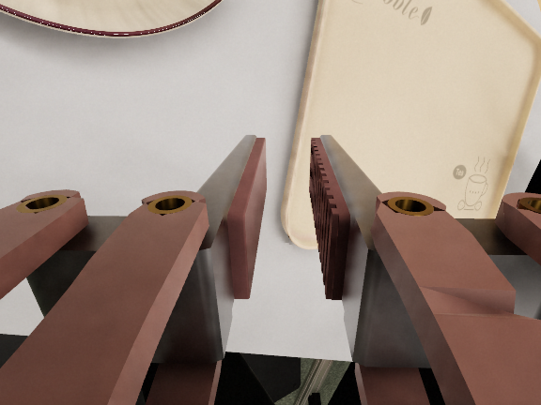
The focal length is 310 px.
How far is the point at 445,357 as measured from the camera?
0.88 inches

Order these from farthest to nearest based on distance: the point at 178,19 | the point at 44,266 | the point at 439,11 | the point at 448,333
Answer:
the point at 439,11 → the point at 178,19 → the point at 44,266 → the point at 448,333

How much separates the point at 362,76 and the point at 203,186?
23.6 cm

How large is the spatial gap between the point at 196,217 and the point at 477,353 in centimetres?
3.2

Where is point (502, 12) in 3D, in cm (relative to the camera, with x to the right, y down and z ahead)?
(25.1, -20.5, 32.7)

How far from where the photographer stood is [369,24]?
0.246m

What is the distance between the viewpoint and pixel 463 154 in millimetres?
373

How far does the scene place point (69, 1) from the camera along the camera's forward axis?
142 millimetres

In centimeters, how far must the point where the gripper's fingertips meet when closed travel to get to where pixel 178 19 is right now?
10.4

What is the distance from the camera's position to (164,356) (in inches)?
1.99

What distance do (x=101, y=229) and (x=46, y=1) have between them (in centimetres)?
14.6

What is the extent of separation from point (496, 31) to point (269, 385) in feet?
2.572

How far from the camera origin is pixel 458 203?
39.9cm

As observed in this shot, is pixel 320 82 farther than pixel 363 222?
Yes

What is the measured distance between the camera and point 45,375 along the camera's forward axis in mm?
21

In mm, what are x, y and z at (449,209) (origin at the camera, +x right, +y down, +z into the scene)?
(230, 9, 390)

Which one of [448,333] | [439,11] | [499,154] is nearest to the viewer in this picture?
[448,333]

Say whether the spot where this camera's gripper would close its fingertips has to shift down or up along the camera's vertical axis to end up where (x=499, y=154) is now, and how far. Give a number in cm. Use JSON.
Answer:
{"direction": "up", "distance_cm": 5.5}

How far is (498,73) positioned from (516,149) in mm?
118

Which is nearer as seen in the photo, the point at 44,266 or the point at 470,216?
the point at 44,266

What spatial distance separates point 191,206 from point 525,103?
530 mm

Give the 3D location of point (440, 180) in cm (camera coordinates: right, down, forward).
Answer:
(20.3, -2.6, 36.2)

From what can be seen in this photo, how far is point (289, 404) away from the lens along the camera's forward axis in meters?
1.348

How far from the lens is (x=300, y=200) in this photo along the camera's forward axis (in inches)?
10.14

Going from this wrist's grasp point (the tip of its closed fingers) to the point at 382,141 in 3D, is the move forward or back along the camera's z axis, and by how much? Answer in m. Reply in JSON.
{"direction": "forward", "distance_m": 0.185}

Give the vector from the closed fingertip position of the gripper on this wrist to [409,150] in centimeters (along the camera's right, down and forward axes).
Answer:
(13.7, -4.1, 20.9)
